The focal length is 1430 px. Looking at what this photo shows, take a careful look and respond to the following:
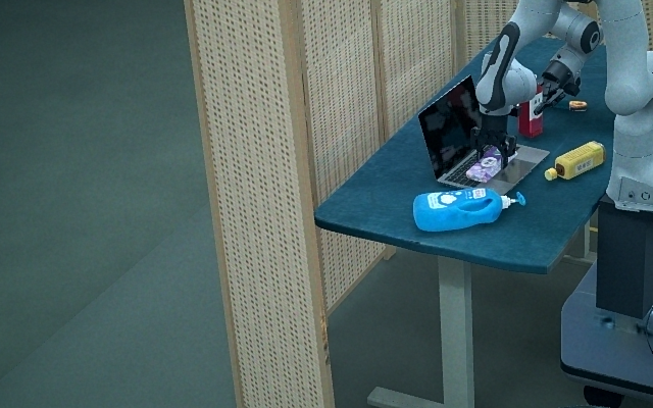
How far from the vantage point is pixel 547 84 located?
13.983ft

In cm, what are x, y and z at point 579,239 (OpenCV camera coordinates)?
(88.1, 12.3, 500.2)

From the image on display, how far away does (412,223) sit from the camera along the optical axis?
390.9 centimetres

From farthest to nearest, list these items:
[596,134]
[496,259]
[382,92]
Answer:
1. [382,92]
2. [596,134]
3. [496,259]

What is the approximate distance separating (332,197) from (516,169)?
53.6cm

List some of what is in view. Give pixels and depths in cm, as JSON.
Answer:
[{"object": "purple toothpaste box", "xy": [489, 165], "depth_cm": 408.3}, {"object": "blue pump bottle", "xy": [451, 217], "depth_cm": 383.2}]

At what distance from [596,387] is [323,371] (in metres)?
0.867

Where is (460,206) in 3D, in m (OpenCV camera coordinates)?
(0.361, 0.007, 3.858)

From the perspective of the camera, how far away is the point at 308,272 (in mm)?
3791

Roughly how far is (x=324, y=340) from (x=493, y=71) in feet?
2.786

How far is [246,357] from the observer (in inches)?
168.28

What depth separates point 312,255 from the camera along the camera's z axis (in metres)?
3.719

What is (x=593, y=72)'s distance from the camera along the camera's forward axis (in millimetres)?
4663

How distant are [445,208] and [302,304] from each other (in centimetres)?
46.5

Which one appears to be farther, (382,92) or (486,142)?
(382,92)

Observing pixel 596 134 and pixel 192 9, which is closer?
pixel 192 9

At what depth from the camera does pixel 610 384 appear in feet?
13.693

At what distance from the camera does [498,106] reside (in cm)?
387.2
